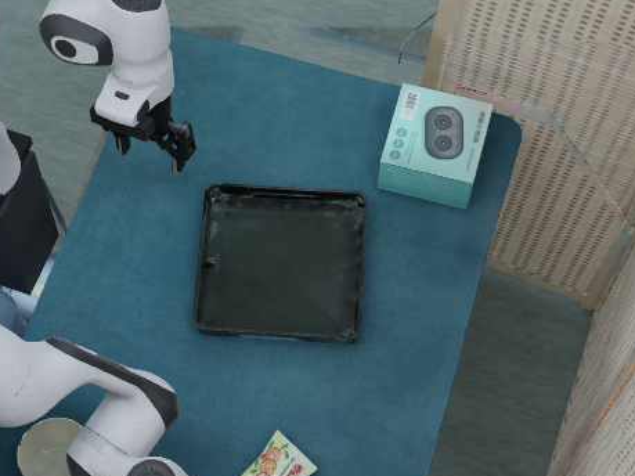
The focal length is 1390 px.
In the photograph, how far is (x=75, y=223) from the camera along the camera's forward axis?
242.8 cm

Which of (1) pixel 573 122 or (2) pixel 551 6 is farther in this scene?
(1) pixel 573 122

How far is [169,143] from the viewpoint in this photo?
2090 millimetres

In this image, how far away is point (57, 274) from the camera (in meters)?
2.383

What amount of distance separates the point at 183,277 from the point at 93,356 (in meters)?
0.575

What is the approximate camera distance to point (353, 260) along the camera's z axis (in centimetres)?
241.3

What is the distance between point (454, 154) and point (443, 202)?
104mm

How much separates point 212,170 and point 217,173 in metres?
0.011

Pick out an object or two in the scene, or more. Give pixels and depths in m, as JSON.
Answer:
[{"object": "black tray", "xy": [270, 262], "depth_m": 2.405}, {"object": "snack bag", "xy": [273, 467], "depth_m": 2.212}, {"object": "teal green box", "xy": [448, 133], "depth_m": 2.424}]

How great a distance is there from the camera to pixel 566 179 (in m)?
2.773

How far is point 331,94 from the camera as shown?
2565 mm

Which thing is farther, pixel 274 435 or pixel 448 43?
pixel 448 43

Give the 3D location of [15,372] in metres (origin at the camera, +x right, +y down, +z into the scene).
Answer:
(-0.368, 0.165, 1.701)

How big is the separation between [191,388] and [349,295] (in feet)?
1.029

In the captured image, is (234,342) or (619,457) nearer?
(619,457)

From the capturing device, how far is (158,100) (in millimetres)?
1997

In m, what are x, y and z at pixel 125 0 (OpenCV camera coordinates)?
(-0.258, -0.318, 1.880)

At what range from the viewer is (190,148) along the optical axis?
6.880ft
